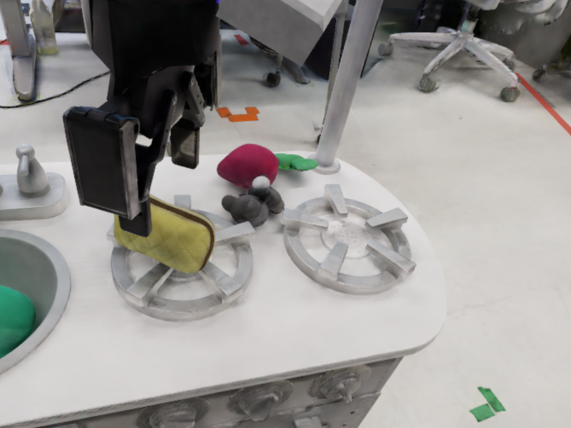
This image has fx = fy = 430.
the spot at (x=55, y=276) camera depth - 0.371 metres
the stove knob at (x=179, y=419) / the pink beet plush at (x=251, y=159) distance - 0.266 metres
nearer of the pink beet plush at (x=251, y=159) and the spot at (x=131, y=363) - The spot at (x=131, y=363)
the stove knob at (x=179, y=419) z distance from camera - 0.332 metres
